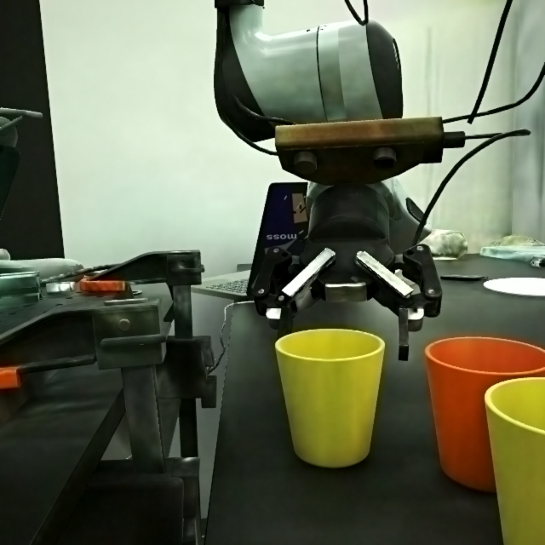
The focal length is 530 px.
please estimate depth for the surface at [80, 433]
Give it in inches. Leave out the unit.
8.6

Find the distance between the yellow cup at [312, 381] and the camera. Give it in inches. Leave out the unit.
13.7

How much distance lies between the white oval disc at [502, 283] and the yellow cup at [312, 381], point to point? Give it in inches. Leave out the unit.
29.7

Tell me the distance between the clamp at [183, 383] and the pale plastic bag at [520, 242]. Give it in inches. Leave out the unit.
48.4

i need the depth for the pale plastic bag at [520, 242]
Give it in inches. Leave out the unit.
56.0

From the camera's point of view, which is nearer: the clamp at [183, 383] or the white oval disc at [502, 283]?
clamp

